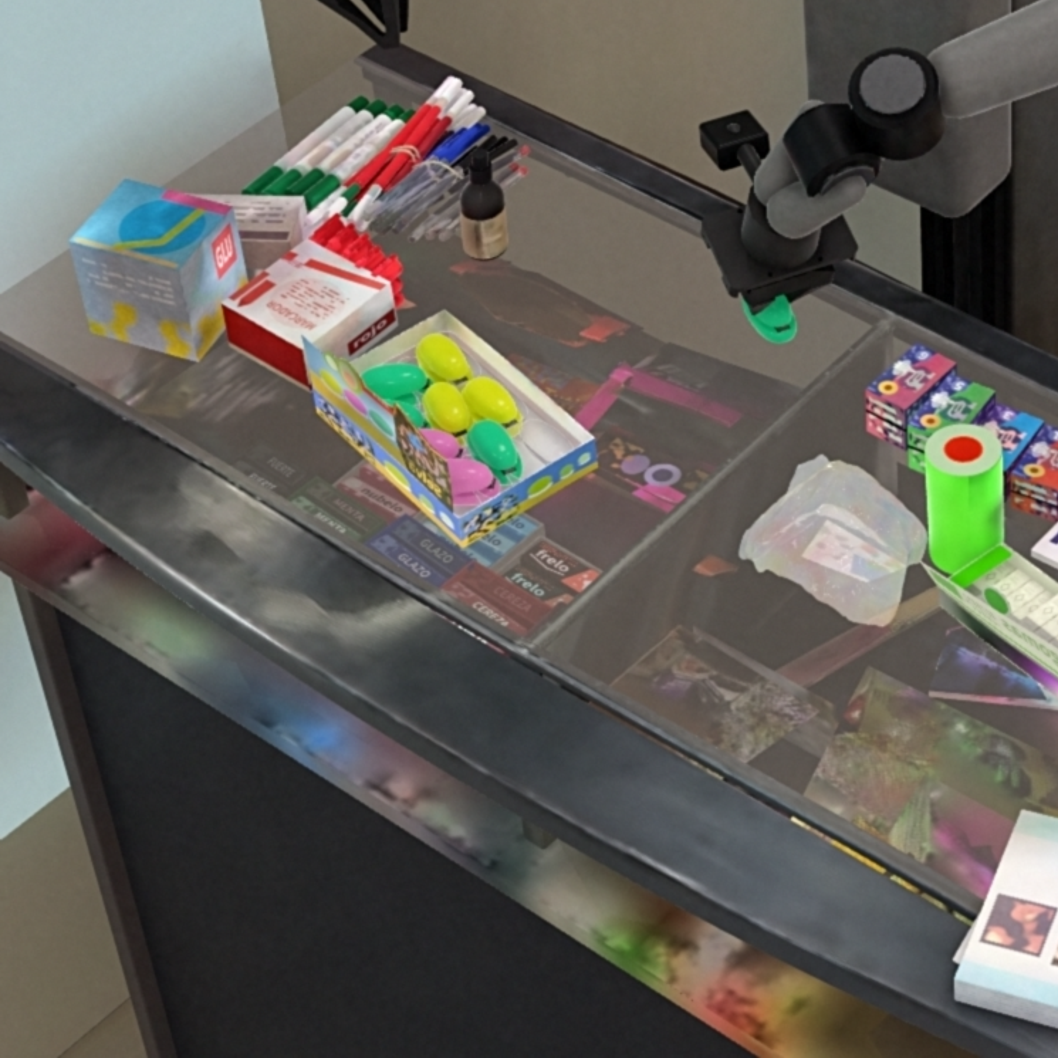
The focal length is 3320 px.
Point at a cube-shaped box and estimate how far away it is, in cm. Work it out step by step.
Pixel: (149, 262)
Edges: (135, 344), (177, 191)
Span in pixels = √((177 - 135)² + (344 - 191)²) = 159 px
Actual span ≈ 12.6 cm
Depth = focal length × actual span / span in pixels = 3320 × 12.6 / 159 = 263.1 cm
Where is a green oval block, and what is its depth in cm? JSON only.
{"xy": [500, 457], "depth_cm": 246.2}
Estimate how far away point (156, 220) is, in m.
2.588
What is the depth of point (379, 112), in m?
2.792
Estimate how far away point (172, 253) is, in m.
2.557
